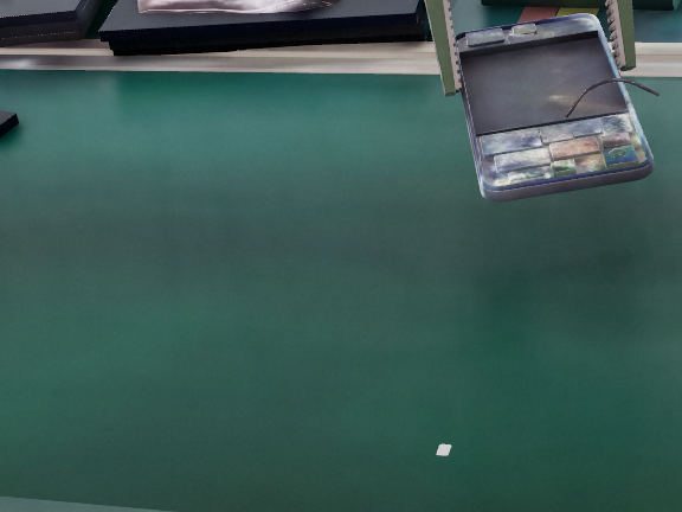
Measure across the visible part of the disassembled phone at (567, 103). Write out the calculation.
True span ~ 8.5 cm
Edges: (466, 119), (651, 90)
Span in the image = sqrt((651 - 466)**2 + (119 - 90)**2) = 187 px
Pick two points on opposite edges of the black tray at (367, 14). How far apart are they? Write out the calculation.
True span ~ 19.7 cm
Edges: (104, 21), (422, 4)
Span in the image = sqrt((422 - 104)**2 + (21 - 4)**2) = 318 px
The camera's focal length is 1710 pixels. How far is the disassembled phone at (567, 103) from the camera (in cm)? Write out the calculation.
Distance from the camera = focal length * true span / span in the image = 1710 * 8.5 / 187 = 77.7 cm
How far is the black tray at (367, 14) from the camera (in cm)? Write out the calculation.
Distance from the camera = focal length * true span / span in the image = 1710 * 19.7 / 318 = 105.9 cm
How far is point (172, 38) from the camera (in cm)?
103.1
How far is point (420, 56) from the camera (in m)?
1.006
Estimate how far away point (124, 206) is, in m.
0.895
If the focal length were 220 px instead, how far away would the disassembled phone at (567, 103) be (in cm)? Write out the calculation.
Distance from the camera = focal length * true span / span in the image = 220 * 8.5 / 187 = 10.0 cm
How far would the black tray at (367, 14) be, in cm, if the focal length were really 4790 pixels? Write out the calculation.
Distance from the camera = focal length * true span / span in the image = 4790 * 19.7 / 318 = 296.7 cm
